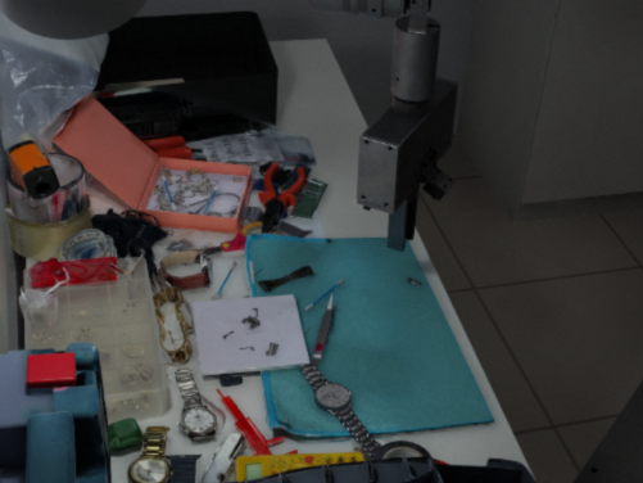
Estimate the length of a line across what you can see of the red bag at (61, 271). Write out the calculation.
Real span ≈ 8.8 cm
Edges: (28, 274), (110, 267)
Apparent span = sqrt((110 - 28)^2 + (274 - 267)^2) = 82 px
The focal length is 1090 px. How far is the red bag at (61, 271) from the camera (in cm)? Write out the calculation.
Depth = focal length * real span / apparent span = 1090 * 8.8 / 82 = 117.0 cm
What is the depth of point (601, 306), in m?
2.541
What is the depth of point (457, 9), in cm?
285.9
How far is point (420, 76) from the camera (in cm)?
112.2
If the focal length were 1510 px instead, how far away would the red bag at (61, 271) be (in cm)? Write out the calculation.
Depth = focal length * real span / apparent span = 1510 * 8.8 / 82 = 162.0 cm
